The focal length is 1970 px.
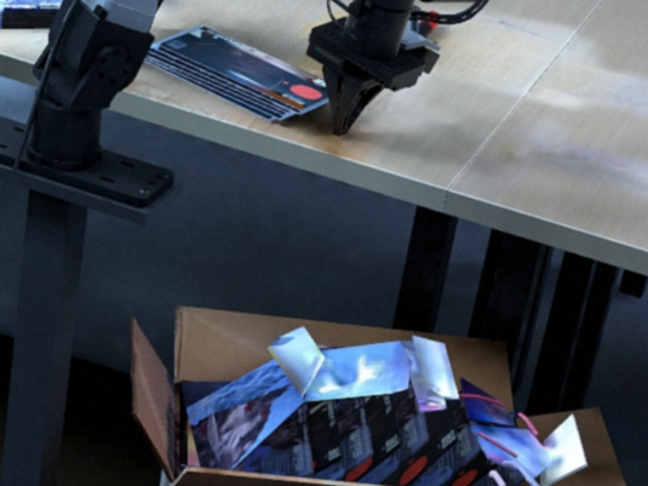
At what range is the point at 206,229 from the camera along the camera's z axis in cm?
332.5

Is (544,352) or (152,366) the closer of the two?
(152,366)

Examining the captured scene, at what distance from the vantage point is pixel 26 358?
187.1cm

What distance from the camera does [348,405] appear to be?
198.7 centimetres

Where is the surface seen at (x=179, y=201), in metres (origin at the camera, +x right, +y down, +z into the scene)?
(-0.249, -0.071, 3.401)

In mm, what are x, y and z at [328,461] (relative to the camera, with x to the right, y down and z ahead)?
(5, 211, 1910)

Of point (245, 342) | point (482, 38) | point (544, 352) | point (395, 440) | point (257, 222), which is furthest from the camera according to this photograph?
point (257, 222)

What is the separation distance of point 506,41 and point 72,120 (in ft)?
2.299

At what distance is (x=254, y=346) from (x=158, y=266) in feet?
3.777

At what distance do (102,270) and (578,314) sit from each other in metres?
0.873

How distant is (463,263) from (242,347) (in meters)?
1.352

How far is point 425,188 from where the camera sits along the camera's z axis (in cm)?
191.4

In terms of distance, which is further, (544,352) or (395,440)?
(544,352)

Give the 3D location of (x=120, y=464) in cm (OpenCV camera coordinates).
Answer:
(-27.8, 30.3, 268.1)

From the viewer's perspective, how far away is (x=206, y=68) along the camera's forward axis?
2.011 meters

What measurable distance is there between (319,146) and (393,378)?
245 mm

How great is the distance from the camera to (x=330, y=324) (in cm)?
208.8

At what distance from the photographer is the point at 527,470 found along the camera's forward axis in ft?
6.204

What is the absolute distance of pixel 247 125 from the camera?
1.965m

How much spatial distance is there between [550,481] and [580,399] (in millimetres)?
1086

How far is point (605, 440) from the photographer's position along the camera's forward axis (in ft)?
6.601

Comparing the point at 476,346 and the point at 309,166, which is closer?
the point at 309,166

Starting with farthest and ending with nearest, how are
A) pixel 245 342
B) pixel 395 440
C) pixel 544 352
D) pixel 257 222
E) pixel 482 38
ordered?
pixel 257 222, pixel 544 352, pixel 482 38, pixel 245 342, pixel 395 440
